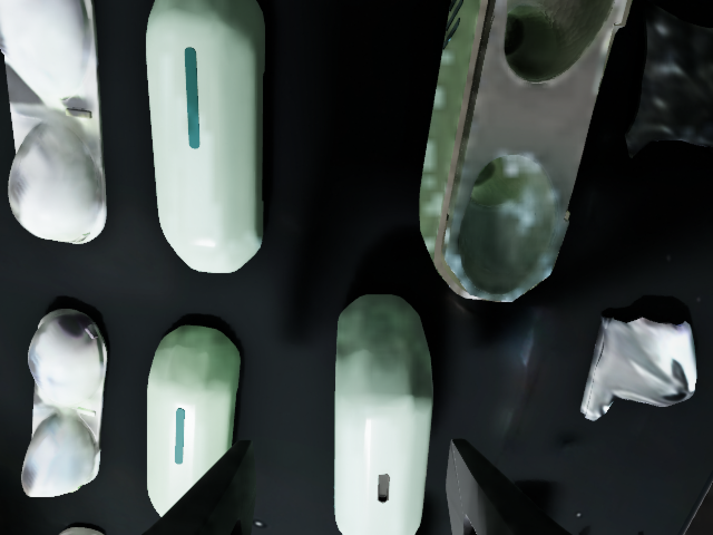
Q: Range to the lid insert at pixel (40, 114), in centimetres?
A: 9.8
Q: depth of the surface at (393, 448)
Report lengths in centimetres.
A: 9.5
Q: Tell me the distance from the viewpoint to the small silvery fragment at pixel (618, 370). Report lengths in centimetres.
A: 11.9
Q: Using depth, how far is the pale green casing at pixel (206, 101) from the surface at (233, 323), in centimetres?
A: 5.5
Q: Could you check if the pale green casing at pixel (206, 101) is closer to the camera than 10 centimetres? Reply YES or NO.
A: YES.
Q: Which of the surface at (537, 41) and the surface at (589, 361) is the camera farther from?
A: surface at (589, 361)
